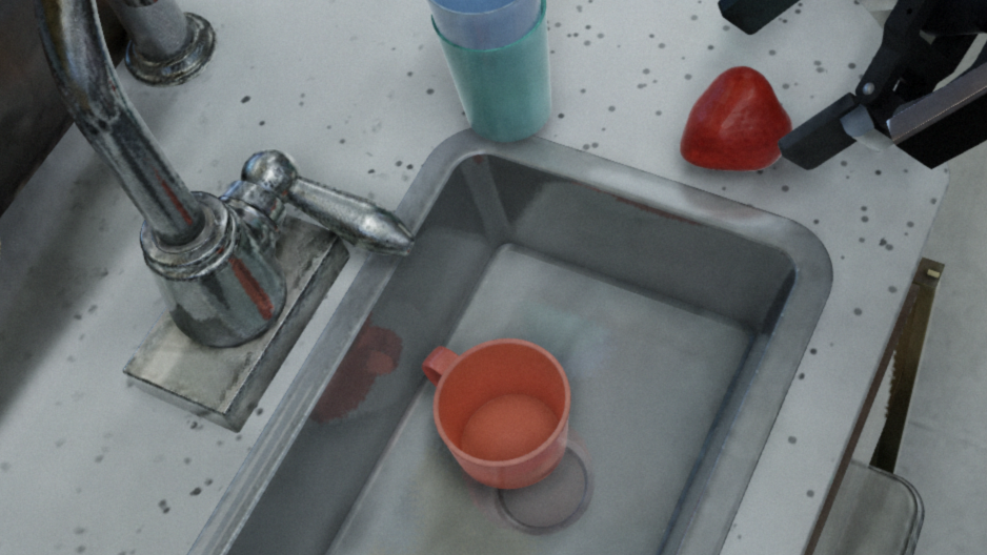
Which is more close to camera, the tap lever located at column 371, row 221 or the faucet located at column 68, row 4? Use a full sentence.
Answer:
Of the faucet located at column 68, row 4 and the tap lever located at column 371, row 221, the one nearer the lens is the faucet.
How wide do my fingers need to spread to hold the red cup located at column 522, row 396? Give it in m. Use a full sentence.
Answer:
The red cup located at column 522, row 396 measures 0.057m across.
